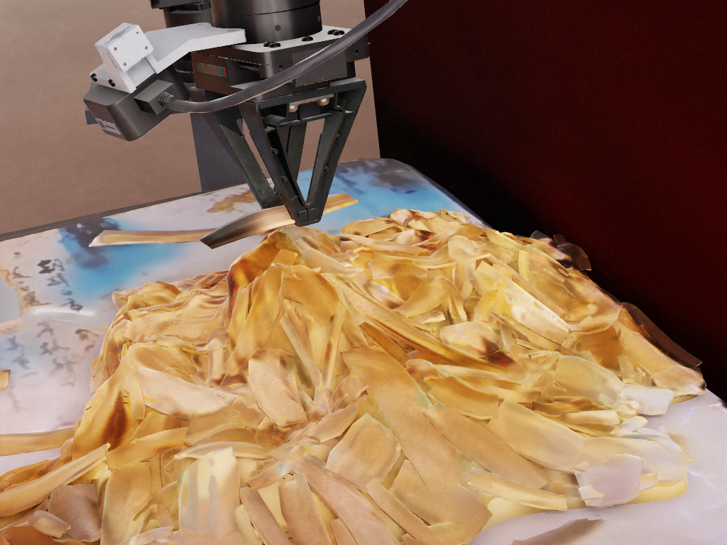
viewer distance to the spot at (52, 482) ... 79 cm
the spot at (272, 20) vs the spot at (574, 115) nearer ... the spot at (272, 20)
range to the spot at (189, 385) ... 84 cm
direct distance the spot at (52, 482)–the spot at (272, 20) ... 26 cm
est. distance the spot at (189, 385) to the spot at (665, 28) ... 34 cm
the spot at (665, 28) distance from lens ... 94 cm
the spot at (664, 40) camera depth ... 95 cm
